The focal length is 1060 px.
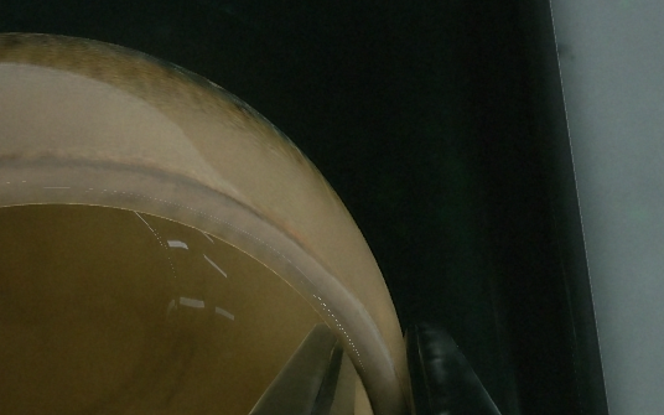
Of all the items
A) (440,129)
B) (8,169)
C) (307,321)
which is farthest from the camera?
(440,129)

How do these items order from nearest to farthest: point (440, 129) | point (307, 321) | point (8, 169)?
point (8, 169) → point (307, 321) → point (440, 129)

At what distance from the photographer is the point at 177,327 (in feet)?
0.657

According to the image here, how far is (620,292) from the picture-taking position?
236 millimetres

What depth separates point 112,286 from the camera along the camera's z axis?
0.196 metres

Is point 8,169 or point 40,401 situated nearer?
point 8,169

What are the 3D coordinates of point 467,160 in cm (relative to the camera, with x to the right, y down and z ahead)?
(2.9, -1.0, 22.7)

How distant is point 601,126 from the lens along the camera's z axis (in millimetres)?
229

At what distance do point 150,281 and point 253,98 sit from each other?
0.155 feet

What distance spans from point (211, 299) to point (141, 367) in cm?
1.9

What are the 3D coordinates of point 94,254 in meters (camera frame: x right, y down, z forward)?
(-0.043, 0.008, 0.193)

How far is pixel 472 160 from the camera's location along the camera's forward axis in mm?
226

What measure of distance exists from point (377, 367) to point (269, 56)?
0.113 m

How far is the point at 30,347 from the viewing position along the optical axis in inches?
7.63

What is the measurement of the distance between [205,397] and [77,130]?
0.318ft

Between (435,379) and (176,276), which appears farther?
(176,276)

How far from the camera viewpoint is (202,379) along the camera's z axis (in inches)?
7.87

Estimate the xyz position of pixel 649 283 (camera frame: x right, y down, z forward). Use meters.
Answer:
(0.072, 0.017, 0.236)

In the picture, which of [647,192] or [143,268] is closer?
[143,268]

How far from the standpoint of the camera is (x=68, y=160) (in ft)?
0.354

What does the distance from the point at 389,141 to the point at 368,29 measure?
0.080 feet

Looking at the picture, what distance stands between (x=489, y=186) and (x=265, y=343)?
0.208ft

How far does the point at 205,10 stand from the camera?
8.59 inches
